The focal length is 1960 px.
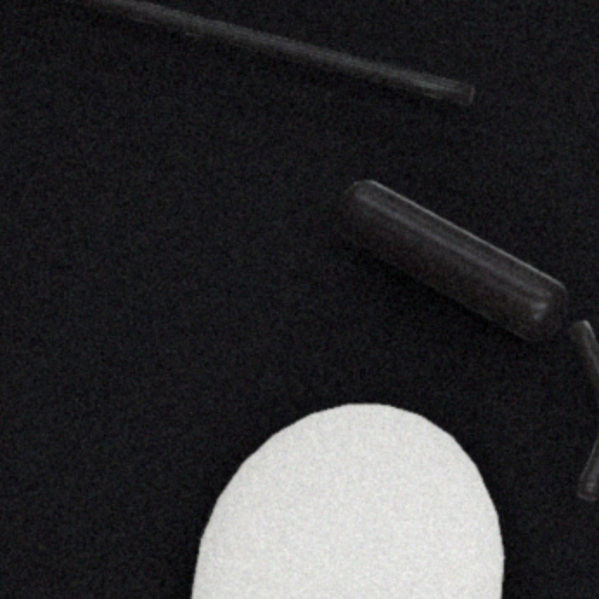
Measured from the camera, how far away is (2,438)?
31.3 centimetres

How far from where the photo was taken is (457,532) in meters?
0.268

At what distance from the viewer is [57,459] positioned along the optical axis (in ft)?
1.018

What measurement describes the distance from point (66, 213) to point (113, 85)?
29 millimetres

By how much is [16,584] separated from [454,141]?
0.109 meters

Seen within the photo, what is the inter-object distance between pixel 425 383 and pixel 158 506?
1.85 inches

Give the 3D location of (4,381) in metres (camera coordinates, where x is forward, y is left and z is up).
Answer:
(0.320, 0.048, -0.013)

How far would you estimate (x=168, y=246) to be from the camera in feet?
1.093

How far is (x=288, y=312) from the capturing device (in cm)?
32.3

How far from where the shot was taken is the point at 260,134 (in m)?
0.346

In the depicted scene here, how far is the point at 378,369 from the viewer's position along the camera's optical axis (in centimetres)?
31.5

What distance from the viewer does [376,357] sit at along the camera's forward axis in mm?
317

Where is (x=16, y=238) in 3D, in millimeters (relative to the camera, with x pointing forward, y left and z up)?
(337, 48, 10)

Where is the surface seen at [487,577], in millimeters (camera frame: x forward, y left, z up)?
(269, -26, -38)

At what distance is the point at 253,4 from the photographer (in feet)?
1.195
